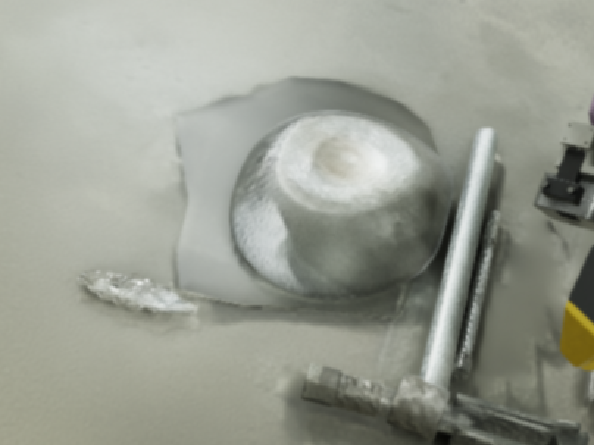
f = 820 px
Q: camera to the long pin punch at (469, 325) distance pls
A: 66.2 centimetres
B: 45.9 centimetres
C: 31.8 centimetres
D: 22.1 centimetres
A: A
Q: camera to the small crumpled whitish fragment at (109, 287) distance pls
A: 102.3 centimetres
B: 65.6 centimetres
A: B
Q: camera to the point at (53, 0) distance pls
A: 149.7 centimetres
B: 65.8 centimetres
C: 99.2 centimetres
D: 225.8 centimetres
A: C
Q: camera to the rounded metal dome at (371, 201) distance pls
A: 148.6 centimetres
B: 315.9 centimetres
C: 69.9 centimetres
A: C
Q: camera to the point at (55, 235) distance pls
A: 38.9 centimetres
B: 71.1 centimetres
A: B
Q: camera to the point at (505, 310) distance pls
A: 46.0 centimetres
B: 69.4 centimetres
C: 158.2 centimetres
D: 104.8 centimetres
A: B
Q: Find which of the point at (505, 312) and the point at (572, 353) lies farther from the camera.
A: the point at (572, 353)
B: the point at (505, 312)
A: B
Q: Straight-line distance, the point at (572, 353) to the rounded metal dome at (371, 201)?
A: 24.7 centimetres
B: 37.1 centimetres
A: A
